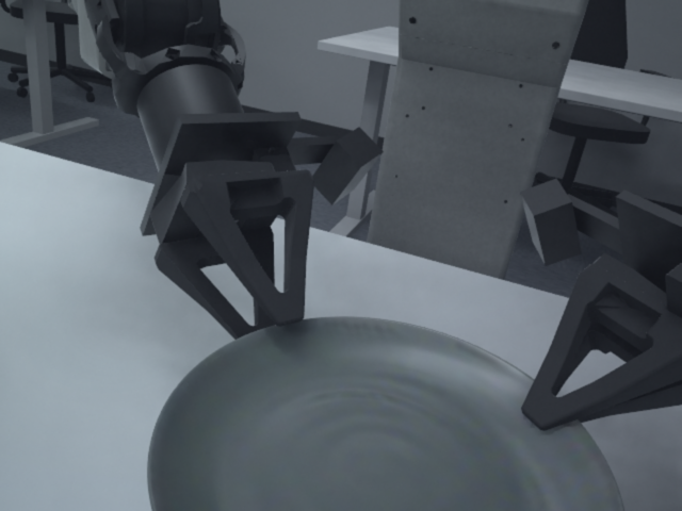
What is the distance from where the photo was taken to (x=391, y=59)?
1.893 meters

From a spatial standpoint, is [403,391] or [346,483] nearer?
[346,483]

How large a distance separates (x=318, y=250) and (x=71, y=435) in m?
0.297

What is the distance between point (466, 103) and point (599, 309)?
1.518 feet

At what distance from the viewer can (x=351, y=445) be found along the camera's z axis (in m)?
0.267

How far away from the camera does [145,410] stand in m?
0.368

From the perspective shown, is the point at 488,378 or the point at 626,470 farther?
the point at 626,470

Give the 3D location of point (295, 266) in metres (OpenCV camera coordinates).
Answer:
(-0.023, 0.006, 0.311)

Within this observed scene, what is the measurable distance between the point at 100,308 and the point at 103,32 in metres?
0.203

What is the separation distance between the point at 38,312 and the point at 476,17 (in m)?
0.489

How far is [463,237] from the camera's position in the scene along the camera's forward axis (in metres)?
0.778

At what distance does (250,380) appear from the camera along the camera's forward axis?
28.7 centimetres

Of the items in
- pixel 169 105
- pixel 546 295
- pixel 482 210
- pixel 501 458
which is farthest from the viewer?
pixel 482 210

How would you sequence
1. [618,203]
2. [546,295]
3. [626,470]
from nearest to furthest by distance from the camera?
1. [618,203]
2. [626,470]
3. [546,295]

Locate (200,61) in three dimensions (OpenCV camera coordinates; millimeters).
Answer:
(-78, -109, 348)

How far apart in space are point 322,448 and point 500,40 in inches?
20.52

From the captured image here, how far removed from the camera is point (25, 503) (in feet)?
0.986

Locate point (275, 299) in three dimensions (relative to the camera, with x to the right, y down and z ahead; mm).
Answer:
(-32, 21, 300)

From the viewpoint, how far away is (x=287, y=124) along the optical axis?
323mm

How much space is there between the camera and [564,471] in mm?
261

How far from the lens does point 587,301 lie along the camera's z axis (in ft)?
0.972

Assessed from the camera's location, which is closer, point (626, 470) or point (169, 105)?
point (169, 105)

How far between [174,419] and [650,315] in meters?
0.212
